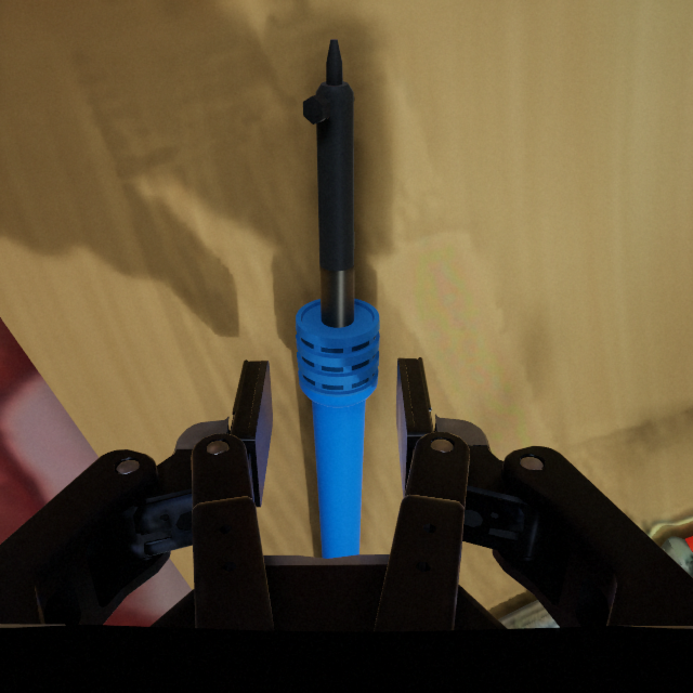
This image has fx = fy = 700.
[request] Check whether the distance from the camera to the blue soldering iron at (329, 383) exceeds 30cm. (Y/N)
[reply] N.
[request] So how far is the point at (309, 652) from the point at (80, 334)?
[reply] 21.3cm.
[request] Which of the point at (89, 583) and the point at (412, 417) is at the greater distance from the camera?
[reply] The point at (412, 417).
